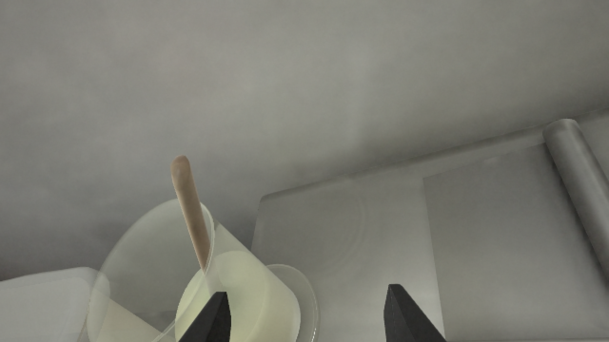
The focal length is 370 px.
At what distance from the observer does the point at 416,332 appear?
81mm

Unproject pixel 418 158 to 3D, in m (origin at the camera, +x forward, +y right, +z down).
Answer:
(0.373, 0.113, -0.013)

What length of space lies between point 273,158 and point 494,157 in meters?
0.237

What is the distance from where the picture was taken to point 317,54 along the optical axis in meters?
0.324

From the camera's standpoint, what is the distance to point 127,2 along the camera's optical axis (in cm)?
30.4

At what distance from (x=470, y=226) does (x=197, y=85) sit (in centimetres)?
28.1

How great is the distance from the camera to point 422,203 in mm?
340

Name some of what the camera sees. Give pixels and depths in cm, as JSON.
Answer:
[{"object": "pastry brush", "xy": [193, 214], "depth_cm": 20.4}]

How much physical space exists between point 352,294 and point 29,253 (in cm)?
81.9

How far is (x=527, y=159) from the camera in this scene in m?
0.311

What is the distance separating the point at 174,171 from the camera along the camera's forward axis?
18.6 cm

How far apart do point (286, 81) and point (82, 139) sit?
284 millimetres

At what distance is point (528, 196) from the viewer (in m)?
0.294

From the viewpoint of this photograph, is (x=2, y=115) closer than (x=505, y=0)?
No

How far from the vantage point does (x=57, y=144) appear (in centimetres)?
47.7

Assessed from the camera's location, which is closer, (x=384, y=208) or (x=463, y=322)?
(x=463, y=322)

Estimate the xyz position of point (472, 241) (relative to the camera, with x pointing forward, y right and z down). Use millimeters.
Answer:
(296, 133, 56)

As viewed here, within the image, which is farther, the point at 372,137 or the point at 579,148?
the point at 372,137
